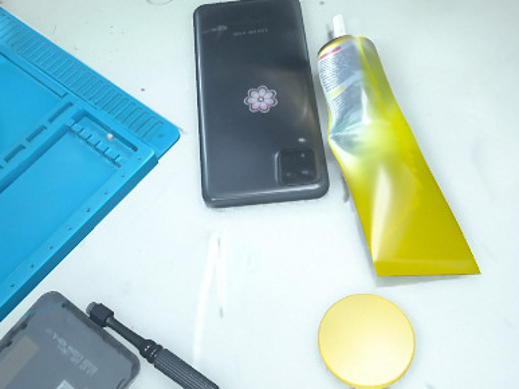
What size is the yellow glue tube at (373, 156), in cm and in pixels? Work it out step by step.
Physical size ≈ 15.3 cm
Endpoints: (322, 46), (430, 276)
Apparent size = √((430 − 322)² + (276 − 46)²) = 254 px
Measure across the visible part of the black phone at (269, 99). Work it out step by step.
Physical size ≈ 7.6 cm
Endpoints: (197, 107), (314, 95)
Apparent size = √((314 − 197)² + (107 − 95)²) = 118 px
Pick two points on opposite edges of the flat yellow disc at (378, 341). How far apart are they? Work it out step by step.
Physical size ≈ 5.0 cm
Endpoints: (318, 341), (415, 341)
Apparent size = 415 − 318 = 97 px
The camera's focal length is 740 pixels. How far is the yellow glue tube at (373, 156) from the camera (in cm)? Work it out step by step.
Distance = focal length × physical size / apparent size = 740 × 15.3 / 254 = 44.6 cm
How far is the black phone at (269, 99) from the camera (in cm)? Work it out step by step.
Distance = focal length × physical size / apparent size = 740 × 7.6 / 118 = 47.7 cm
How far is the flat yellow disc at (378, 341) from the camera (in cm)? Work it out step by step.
Distance = focal length × physical size / apparent size = 740 × 5.0 / 97 = 38.1 cm
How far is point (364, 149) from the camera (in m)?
0.431
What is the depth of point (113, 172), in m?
0.468
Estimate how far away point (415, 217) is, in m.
0.412
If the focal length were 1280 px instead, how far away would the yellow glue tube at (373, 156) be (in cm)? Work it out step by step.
Distance = focal length × physical size / apparent size = 1280 × 15.3 / 254 = 77.1 cm
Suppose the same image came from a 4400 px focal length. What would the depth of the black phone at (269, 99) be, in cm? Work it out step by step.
Distance = focal length × physical size / apparent size = 4400 × 7.6 / 118 = 283.4 cm
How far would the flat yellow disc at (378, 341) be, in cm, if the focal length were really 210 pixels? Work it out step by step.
Distance = focal length × physical size / apparent size = 210 × 5.0 / 97 = 10.8 cm
